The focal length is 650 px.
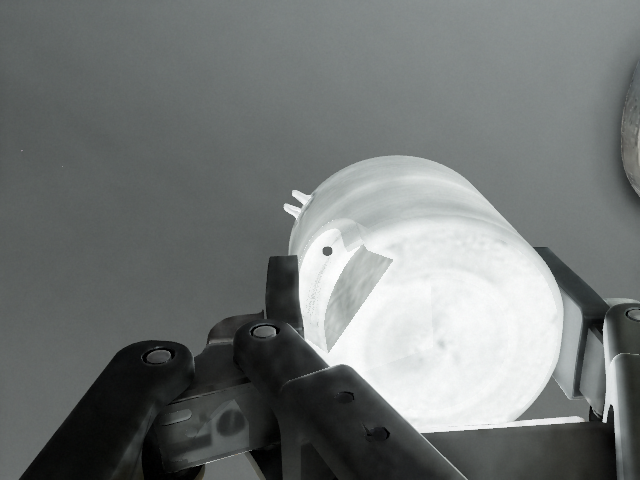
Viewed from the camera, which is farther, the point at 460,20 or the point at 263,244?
the point at 263,244

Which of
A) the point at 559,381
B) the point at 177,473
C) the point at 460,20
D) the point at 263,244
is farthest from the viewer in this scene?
the point at 263,244

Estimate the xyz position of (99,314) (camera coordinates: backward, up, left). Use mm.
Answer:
(-384, -44, 130)

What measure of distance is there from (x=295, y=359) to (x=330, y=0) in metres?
0.258

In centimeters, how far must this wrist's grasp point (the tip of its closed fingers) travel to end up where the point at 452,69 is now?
20.2

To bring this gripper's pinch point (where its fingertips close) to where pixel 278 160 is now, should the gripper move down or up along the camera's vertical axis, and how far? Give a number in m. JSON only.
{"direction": "up", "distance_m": 0.053}

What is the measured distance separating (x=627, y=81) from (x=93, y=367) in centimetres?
34.5

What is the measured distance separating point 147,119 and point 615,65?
248 mm

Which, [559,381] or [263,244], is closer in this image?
[559,381]

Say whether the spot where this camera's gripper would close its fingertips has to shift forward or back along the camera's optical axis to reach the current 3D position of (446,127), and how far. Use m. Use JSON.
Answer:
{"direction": "forward", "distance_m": 0.180}

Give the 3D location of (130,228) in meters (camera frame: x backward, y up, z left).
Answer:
(-0.366, 0.006, 0.106)

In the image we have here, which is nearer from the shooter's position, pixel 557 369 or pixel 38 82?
pixel 557 369

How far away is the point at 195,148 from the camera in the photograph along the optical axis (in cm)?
35.1

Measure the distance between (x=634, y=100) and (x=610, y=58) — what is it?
2.5 cm

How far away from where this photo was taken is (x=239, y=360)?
0.116 meters

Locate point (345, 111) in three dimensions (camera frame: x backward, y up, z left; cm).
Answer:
(-34.6, 6.8, -1.4)

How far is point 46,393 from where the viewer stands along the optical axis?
40.2cm

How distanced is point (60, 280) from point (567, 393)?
0.311 m

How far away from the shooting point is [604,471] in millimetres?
87

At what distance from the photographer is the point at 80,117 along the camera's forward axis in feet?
1.127

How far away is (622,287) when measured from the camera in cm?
38.8

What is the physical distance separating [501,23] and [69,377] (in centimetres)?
32.0

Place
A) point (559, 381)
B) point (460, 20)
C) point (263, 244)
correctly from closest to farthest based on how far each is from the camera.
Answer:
point (559, 381), point (460, 20), point (263, 244)

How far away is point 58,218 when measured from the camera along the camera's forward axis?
36.3 cm

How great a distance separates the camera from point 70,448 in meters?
0.091

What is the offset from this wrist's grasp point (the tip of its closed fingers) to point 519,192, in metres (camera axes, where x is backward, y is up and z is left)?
(-0.194, 0.037, -0.090)

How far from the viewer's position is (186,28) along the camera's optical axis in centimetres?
32.9
